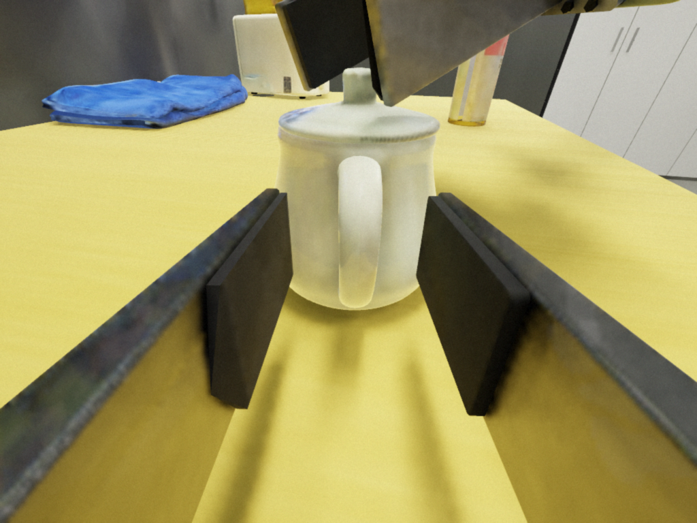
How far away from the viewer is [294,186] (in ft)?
0.35

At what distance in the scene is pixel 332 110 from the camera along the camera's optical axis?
105mm

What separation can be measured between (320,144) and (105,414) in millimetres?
87

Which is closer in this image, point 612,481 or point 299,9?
point 612,481

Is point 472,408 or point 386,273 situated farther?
point 386,273

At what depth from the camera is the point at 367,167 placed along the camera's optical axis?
0.265ft

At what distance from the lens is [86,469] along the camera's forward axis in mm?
24

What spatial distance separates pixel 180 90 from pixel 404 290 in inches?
25.56

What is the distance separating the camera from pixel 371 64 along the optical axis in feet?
0.28

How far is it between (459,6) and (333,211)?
0.07 meters

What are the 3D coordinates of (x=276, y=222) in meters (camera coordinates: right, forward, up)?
(-0.018, 0.075, 0.010)

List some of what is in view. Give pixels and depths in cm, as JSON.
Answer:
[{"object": "blue folded towel", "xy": [173, 107], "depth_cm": 43.8}, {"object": "white teapot lid", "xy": [371, 115], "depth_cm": 10.0}]

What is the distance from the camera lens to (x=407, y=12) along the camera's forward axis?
0.08m

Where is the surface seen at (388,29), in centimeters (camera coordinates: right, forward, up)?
(1.1, 8.0, 6.3)

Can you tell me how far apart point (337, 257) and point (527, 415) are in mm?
75

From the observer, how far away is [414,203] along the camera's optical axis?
10.8cm

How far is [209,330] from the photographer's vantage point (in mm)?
43

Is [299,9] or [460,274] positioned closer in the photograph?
[460,274]
